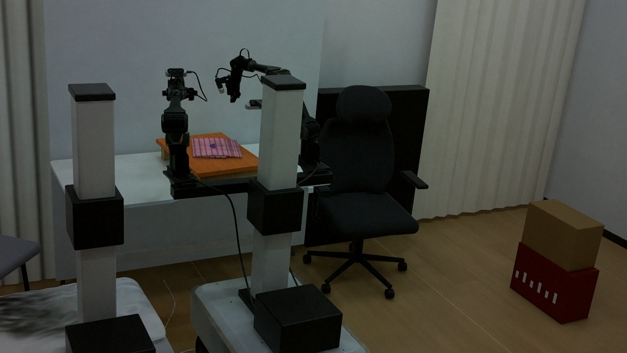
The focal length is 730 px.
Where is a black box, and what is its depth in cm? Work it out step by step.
Location: (307, 329)
Edge pixels: (253, 318), (342, 318)
Span in the image = 342 − 253 = 89 px
Actual span ≈ 35.8 cm
Distance from the camera = focal length × actual span ÷ span in the image = 730 × 35.8 ÷ 89 = 293.6 cm
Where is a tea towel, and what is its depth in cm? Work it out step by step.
Location: (200, 146)
Edge pixels: (192, 148), (239, 148)
Span in the image = 239 − 192 = 47 px
Actual span ≈ 23.4 cm
Distance from the camera = focal length × actual span ÷ span in the image = 730 × 23.4 ÷ 47 = 363.4 cm
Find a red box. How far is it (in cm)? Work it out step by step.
Location: (530, 283)
Edge pixels: (512, 273), (592, 300)
Span in the image = √((592 − 512)² + (300 − 273)²) = 84 px
Actual span ≈ 46.0 cm
Distance from the camera = focal length × actual span ÷ span in the image = 730 × 46.0 ÷ 84 = 399.8 cm
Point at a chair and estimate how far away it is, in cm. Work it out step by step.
Location: (368, 166)
Edge pixels: (360, 263), (382, 90)
Span in the image = √((382 − 360)² + (263 − 90)²) = 174 px
Actual span ≈ 98.9 cm
Distance from the camera = focal length × actual span ÷ span in the image = 730 × 98.9 ÷ 174 = 414.9 cm
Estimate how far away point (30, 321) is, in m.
2.745
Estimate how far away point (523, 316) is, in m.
3.974
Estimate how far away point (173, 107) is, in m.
2.718
